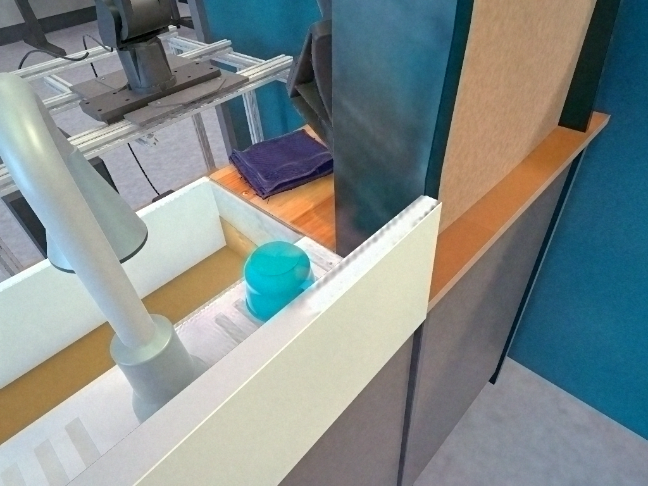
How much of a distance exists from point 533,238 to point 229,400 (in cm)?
46.9

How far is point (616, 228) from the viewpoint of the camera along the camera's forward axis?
572 mm

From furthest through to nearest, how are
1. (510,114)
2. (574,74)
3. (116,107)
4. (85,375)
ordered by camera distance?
(116,107) > (574,74) > (85,375) > (510,114)

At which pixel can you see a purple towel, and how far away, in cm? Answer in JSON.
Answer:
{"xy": [307, 154], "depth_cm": 47.1}

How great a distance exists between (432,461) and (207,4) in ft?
3.455

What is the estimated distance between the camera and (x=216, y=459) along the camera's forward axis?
0.176 metres

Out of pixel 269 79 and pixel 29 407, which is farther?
pixel 269 79

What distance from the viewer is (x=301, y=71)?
0.309m

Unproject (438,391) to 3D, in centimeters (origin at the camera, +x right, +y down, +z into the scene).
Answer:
(13.9, 17.9, 50.4)

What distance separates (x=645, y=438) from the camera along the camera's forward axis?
0.723 meters

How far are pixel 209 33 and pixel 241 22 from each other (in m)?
0.339

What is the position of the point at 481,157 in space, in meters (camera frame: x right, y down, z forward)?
(0.136, -0.074, 0.359)

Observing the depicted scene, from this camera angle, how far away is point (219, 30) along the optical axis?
0.975 m

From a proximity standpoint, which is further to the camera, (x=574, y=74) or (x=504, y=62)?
(x=574, y=74)

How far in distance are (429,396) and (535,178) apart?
265 millimetres

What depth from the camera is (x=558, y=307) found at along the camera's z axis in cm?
70.9

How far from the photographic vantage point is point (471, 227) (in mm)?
371

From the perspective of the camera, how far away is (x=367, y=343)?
0.248 m
